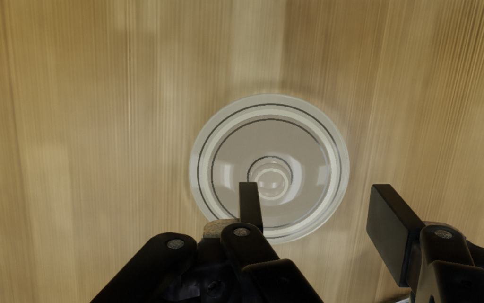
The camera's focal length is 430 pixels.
**Question:** what in-plane offset gets the end effector aligned with pixel (139, 212) in the wrist cam view
I need it in m. Round it. Answer in a sentence.
**Answer:** Move the gripper 0.09 m to the left and 0.05 m down.

**Question:** In a straight line, how far is pixel (350, 171) from the fingertips in m? Round it. Answer in a sentence.
**Answer:** It's 0.09 m.

**Question:** Pixel (464, 4): lateral and vertical shift needed to align the TCP in m? Round it. Reply in plain English.
**Answer:** 0.09 m to the right and 0.07 m up in the tool frame.

**Question:** How far does the camera sit from pixel (464, 4) in m? Round it. Answer in a sentence.
**Answer:** I'd say 0.22 m.

